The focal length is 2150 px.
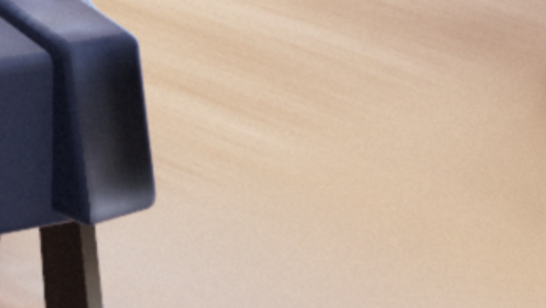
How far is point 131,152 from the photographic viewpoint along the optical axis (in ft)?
1.375

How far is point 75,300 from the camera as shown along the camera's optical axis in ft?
1.447

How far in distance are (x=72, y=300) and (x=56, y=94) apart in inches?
1.99

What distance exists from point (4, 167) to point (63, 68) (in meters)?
0.024

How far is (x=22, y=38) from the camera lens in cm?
41.8

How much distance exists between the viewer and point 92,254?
0.436 metres

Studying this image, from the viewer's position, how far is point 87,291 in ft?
1.433

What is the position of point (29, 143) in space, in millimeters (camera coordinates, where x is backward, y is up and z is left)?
(-417, 2, 47)

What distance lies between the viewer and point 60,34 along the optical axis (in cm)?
41.2

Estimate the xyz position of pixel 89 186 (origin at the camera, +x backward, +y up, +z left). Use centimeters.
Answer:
(-41.3, -0.6, 3.5)

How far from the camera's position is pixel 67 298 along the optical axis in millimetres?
444

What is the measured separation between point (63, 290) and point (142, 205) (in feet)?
0.110

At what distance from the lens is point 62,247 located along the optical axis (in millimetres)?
441

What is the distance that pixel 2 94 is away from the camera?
409 mm

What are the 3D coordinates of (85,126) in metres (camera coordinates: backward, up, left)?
(-0.411, 0.005, 0.036)
